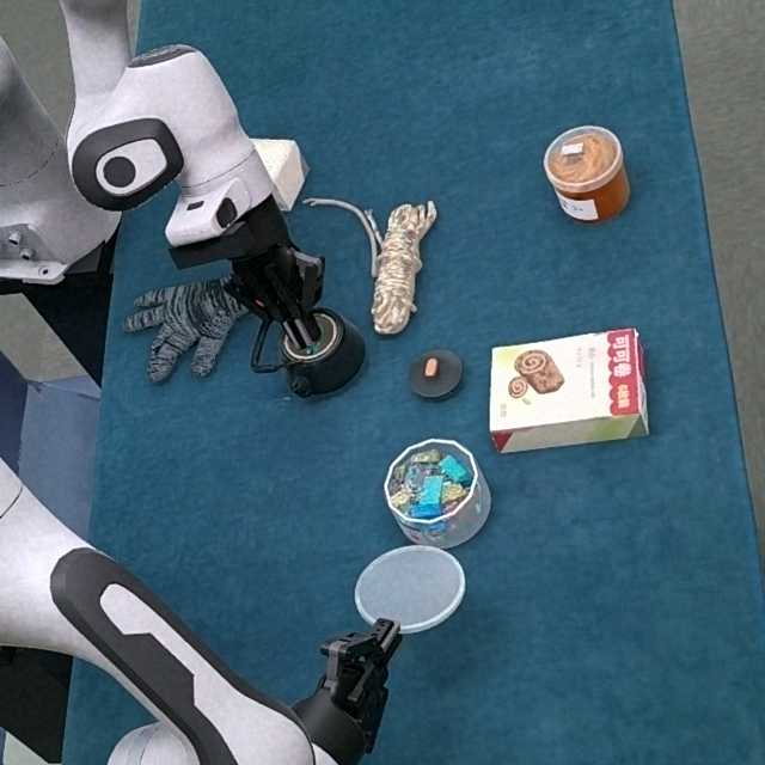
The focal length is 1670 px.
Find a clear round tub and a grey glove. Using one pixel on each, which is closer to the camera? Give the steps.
Clear round tub: at (452, 528), depth ≈ 164.0 cm
Grey glove: at (193, 318), depth ≈ 192.9 cm
Depths: 164.0 < 192.9
Closer to the camera: clear round tub
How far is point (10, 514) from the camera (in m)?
1.18
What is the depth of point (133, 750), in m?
1.26
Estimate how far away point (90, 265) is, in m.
2.01
